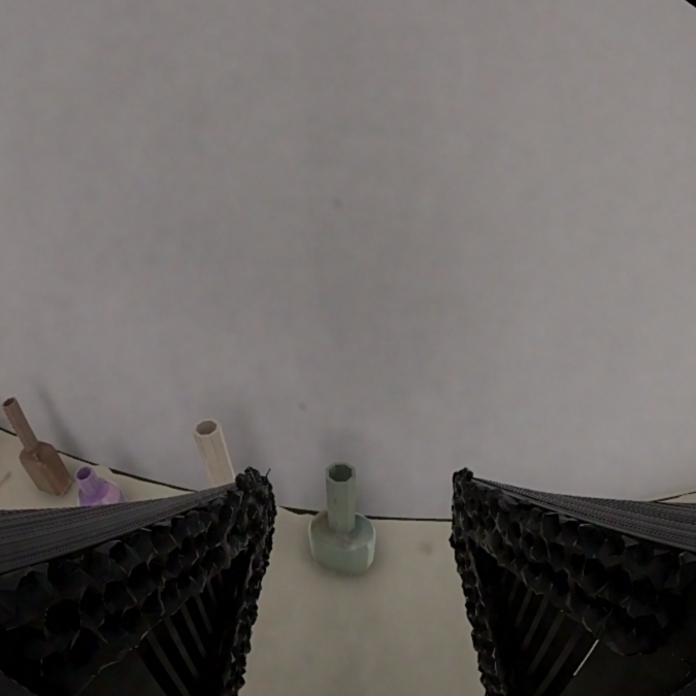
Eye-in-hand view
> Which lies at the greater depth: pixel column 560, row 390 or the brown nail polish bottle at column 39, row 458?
The brown nail polish bottle at column 39, row 458.
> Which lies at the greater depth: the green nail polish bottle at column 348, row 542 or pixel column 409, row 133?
The green nail polish bottle at column 348, row 542.
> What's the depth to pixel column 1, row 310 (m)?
Roughly 0.17 m.
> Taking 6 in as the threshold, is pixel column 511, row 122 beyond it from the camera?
No.
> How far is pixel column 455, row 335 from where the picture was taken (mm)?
Roughly 140 mm.
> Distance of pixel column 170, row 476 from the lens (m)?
Roughly 0.21 m.
